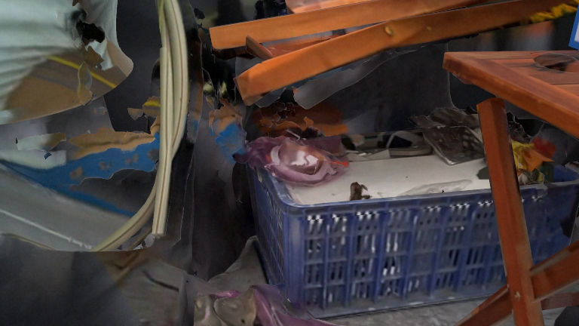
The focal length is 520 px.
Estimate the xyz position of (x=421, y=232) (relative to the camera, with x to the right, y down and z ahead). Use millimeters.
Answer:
(246, 129, 974)

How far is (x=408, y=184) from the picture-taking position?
108.0 centimetres

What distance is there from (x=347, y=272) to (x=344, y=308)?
3.33 inches

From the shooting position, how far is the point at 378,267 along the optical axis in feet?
3.234

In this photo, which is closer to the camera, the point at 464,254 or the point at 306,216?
the point at 306,216

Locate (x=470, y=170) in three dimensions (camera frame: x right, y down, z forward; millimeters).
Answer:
(398, 16, 1155)

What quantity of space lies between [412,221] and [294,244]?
22.0 cm

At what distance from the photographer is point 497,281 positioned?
3.533ft

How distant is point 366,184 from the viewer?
1075 millimetres

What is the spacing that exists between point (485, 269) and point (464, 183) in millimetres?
176

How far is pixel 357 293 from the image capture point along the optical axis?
3.291 ft

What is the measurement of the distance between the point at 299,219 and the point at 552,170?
578 mm

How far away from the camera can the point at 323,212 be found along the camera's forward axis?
893mm

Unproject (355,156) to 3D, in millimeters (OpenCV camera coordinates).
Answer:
(153, -15, 1216)

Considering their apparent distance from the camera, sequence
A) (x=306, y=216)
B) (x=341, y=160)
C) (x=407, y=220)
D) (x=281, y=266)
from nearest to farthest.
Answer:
(x=306, y=216) → (x=407, y=220) → (x=281, y=266) → (x=341, y=160)

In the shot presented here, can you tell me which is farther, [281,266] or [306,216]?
[281,266]

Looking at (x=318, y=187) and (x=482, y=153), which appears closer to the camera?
(x=318, y=187)

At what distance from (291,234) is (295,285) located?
0.111 meters

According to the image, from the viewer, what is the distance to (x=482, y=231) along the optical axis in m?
1.008

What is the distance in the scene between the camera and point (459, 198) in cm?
95.1

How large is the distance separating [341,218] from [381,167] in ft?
0.923

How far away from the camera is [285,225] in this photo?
0.936 m

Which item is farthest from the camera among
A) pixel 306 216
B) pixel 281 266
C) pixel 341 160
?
pixel 341 160
